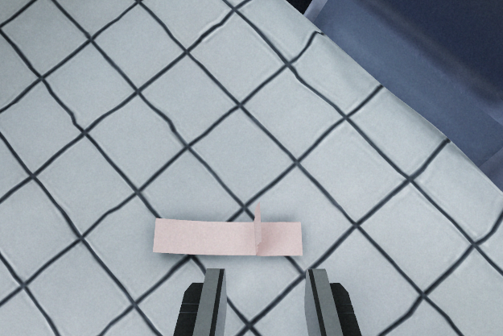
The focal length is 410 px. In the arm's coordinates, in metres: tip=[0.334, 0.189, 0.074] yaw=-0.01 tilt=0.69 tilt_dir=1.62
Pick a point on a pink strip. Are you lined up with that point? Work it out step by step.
Pink strip: pixel (279, 238)
Where the gripper would land, going straight down: (269, 290)
Offset right in the picture ≈ 0.005 m
Offset up in the picture ≈ 0.027 m
Picture right, in the arm's axes = (cos(yaw), sin(yaw)) = (cos(-0.01), sin(-0.01)) = (1.000, -0.010)
Picture up, in the arm's axes = (-sin(yaw), cos(yaw)) = (0.010, 1.000)
Move = offset right * picture right + offset up * picture up = 0.005 * (1.000, -0.010) + 0.027 * (0.010, 1.000) = (0.005, 0.027) m
Target = tip + move = (0.334, 0.189) + (0.005, 0.027) = (0.339, 0.216) m
Length of the move = sqrt(0.005^2 + 0.027^2) = 0.027 m
Lined up (within 0.02 m)? 0.027 >= 0.02, so no
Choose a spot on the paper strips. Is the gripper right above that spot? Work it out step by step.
Paper strips: pixel (243, 238)
Where the gripper would land, going straight down: (269, 290)
Offset right in the picture ≈ -0.013 m
Offset up in the picture ≈ 0.027 m
Picture right, in the arm's axes = (cos(yaw), sin(yaw)) = (cos(-0.01), sin(-0.01)) = (1.000, -0.010)
Picture up, in the arm's axes = (-sin(yaw), cos(yaw)) = (0.010, 1.000)
Move = offset right * picture right + offset up * picture up = -0.013 * (1.000, -0.010) + 0.027 * (0.010, 1.000) = (-0.013, 0.027) m
Target = tip + move = (0.334, 0.189) + (-0.013, 0.027) = (0.321, 0.216) m
Length of the move = sqrt((-0.013)^2 + 0.027^2) = 0.030 m
Lined up (within 0.02 m)? 0.030 >= 0.02, so no
